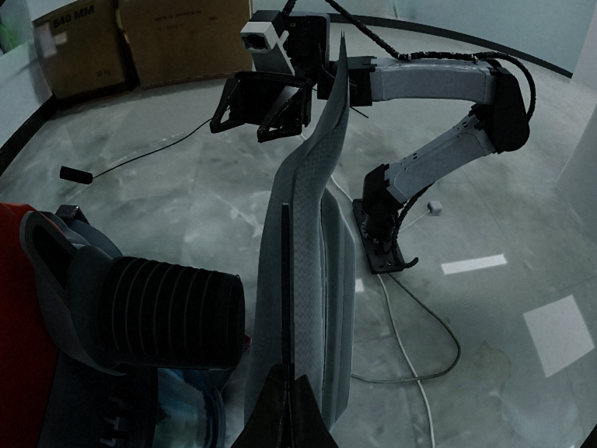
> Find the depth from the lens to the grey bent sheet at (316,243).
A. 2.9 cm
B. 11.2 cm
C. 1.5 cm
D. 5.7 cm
B
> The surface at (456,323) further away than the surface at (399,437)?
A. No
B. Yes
B
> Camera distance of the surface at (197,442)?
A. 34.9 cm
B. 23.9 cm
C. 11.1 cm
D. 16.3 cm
B
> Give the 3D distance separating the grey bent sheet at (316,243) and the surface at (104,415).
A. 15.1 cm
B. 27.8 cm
A
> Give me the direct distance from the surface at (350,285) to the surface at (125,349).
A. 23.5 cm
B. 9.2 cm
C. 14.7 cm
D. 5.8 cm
A
